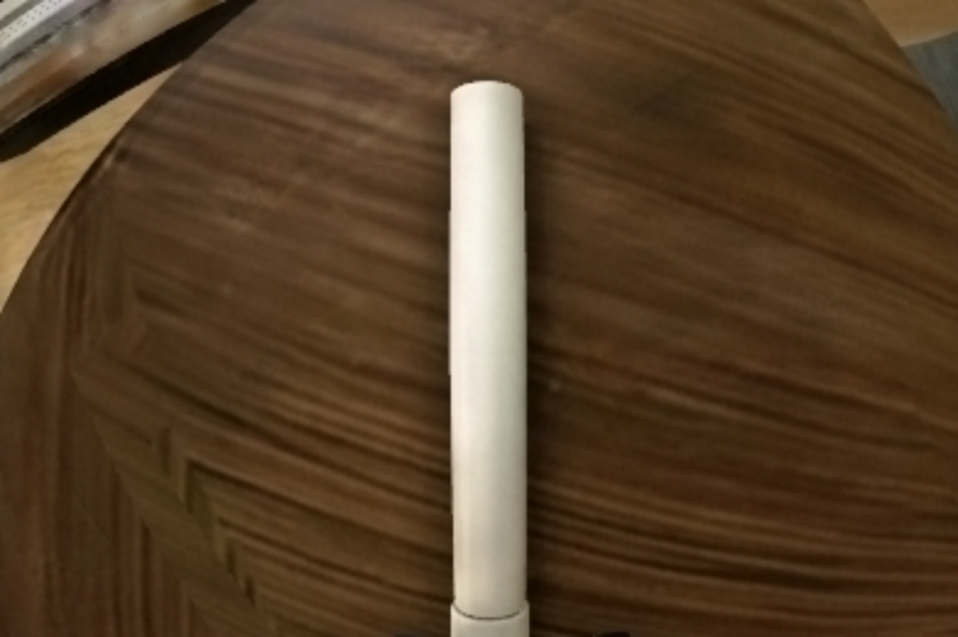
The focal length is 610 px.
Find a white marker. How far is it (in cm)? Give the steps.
Pixel: (474, 233)
Opposite edges: (450, 350), (526, 350)
Apparent span = 526 - 450 = 76 px
Physical span: about 1.4 cm
Depth = focal length * physical span / apparent span = 610 * 1.4 / 76 = 11.2 cm
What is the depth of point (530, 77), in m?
0.125
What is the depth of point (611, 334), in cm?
12.1
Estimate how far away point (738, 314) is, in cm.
12.2
